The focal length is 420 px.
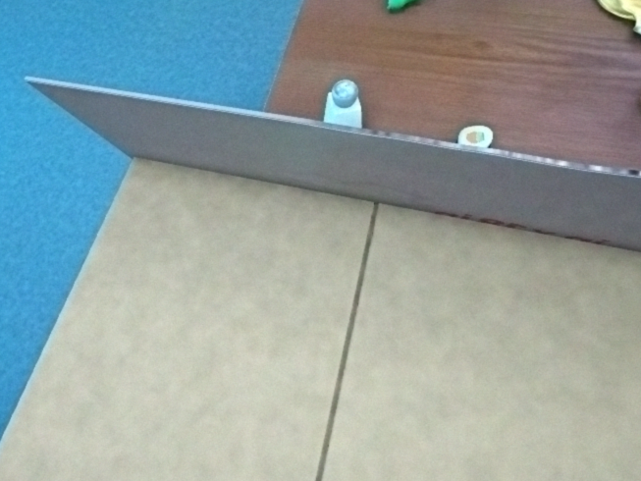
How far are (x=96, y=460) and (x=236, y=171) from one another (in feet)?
0.975

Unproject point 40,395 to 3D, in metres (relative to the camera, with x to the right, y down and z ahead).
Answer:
(-0.260, 0.143, 0.359)

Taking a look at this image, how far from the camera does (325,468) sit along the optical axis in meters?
0.342

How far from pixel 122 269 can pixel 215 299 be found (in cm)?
10.6

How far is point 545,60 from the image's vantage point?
20.24 inches

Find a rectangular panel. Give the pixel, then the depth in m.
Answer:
(401, 172), 0.339 m

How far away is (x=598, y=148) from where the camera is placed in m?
0.466

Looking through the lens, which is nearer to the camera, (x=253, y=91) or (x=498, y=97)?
(x=498, y=97)

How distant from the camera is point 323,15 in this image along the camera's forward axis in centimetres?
55.1

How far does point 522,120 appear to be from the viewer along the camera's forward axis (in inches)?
18.92

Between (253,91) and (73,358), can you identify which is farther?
(253,91)

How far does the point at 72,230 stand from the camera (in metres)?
1.185

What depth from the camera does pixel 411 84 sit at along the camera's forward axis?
50.2 cm

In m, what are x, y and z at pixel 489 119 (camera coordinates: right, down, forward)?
(0.179, -0.132, 0.482)

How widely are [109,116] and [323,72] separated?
10.49 inches

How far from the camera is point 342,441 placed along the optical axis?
35.1cm

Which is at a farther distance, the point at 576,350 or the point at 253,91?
the point at 253,91

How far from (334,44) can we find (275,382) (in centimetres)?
40.7
